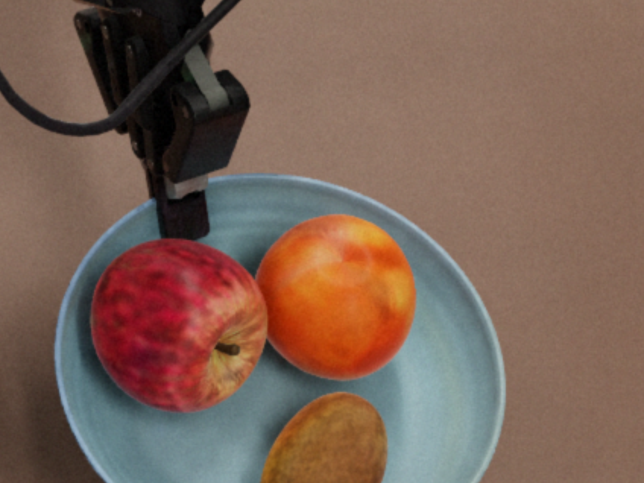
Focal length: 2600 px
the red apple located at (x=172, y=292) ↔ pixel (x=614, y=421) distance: 10.9 inches.
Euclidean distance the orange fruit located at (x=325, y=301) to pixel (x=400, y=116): 11.2 inches.
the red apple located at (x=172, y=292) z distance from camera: 42.6 inches.
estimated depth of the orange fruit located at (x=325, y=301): 43.4 inches.
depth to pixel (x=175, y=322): 42.5 inches.
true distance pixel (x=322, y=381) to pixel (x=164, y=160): 4.8 inches.
